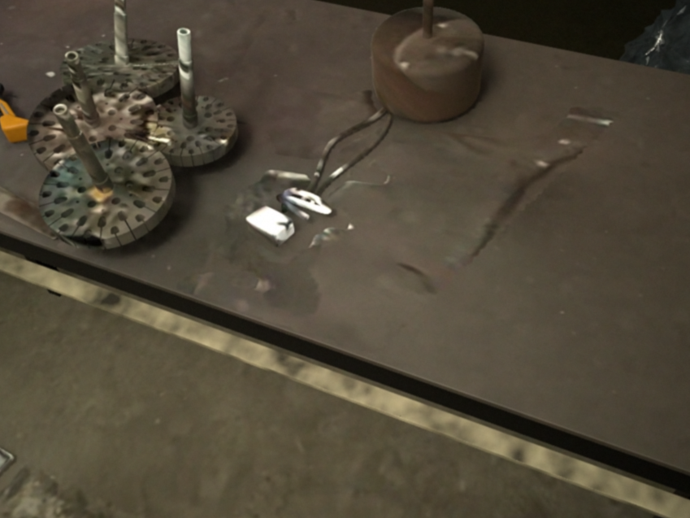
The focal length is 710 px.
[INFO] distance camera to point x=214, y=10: 899 mm
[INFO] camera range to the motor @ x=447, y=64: 692 mm
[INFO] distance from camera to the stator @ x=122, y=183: 650 mm
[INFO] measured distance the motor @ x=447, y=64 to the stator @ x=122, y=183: 328 mm
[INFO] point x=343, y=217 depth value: 670 mm
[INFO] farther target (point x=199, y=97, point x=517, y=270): point x=199, y=97
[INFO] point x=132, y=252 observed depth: 661 mm
